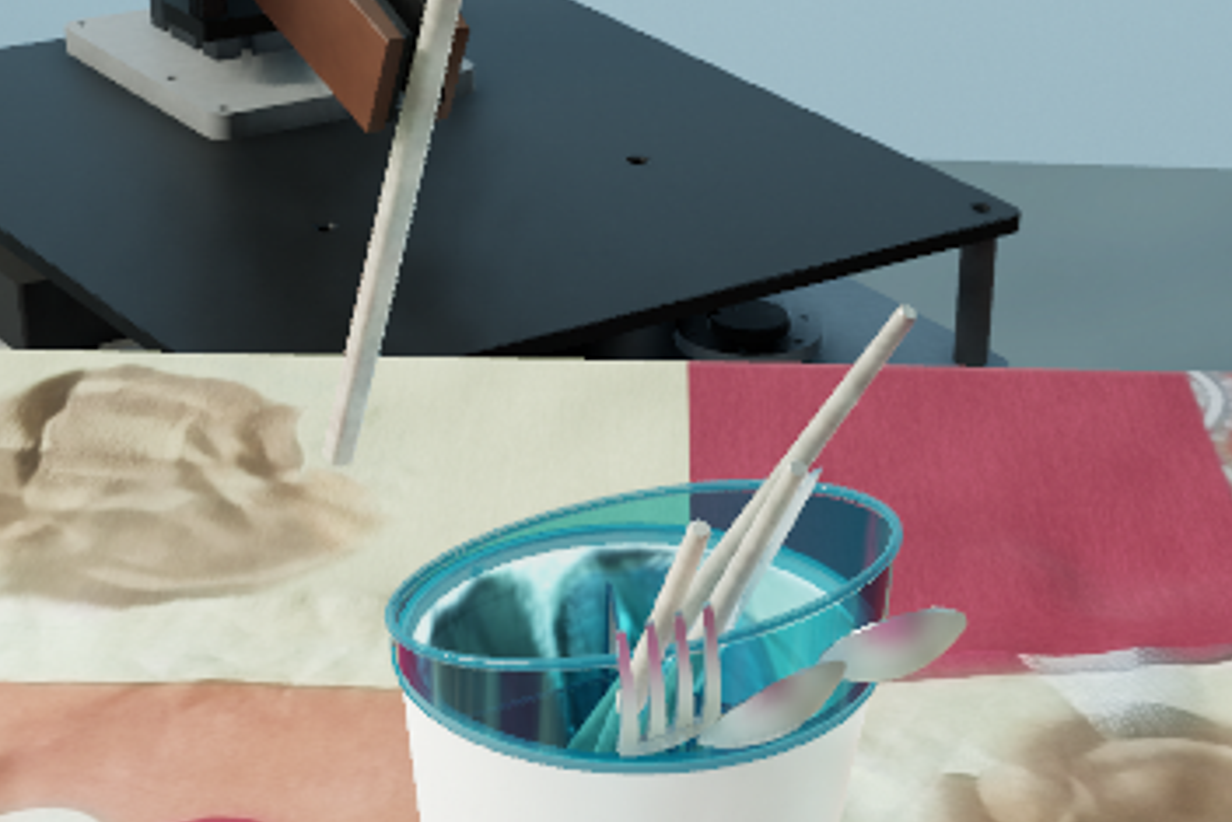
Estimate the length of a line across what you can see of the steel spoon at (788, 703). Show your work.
Physical span ≈ 3.5 cm
Opposite edges: (712, 745), (842, 674)
Span in the image = √((842 − 712)² + (745 − 674)²) = 148 px
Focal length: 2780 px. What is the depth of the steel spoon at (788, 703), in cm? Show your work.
Distance = focal length × physical span ÷ span in the image = 2780 × 3.5 ÷ 148 = 65.7 cm
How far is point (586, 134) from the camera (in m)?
1.578
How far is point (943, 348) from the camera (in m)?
1.582
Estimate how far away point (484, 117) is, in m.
1.592
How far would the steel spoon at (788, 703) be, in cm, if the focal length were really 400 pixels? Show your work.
Distance = focal length × physical span ÷ span in the image = 400 × 3.5 ÷ 148 = 9.5 cm
